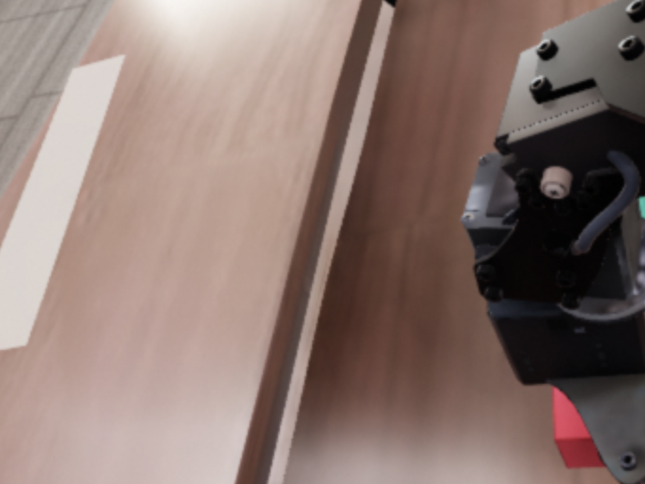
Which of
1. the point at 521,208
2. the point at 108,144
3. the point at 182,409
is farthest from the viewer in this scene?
the point at 108,144

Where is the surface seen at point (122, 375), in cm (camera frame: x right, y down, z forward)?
(-8.6, 5.7, 34.5)

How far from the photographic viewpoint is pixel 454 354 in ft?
1.43

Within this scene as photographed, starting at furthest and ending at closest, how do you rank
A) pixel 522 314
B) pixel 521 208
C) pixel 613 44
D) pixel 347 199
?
pixel 347 199
pixel 522 314
pixel 521 208
pixel 613 44

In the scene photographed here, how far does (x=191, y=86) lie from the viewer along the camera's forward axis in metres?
0.46

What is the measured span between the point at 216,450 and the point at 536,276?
0.489 feet

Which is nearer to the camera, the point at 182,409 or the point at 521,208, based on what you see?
the point at 521,208

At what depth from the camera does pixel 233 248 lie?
0.37 m

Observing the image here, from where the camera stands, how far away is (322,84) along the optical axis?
0.42 metres

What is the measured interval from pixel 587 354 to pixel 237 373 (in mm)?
140

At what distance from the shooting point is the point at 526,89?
18.7 cm

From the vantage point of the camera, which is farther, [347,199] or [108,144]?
[347,199]

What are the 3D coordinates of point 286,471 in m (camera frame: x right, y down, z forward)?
(-0.019, 0.125, 0.432)

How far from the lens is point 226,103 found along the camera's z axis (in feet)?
1.44

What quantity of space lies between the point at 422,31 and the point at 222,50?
214mm

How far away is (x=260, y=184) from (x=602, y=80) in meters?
0.24

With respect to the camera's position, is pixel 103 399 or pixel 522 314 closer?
pixel 522 314

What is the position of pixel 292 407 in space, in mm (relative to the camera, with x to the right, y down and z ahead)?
(-17, 95, 455)

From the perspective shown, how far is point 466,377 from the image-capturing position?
1.395ft

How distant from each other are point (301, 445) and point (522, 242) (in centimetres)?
26.7

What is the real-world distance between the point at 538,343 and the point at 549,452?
156 millimetres

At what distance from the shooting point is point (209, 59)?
18.62 inches

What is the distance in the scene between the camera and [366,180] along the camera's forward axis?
1.791 ft
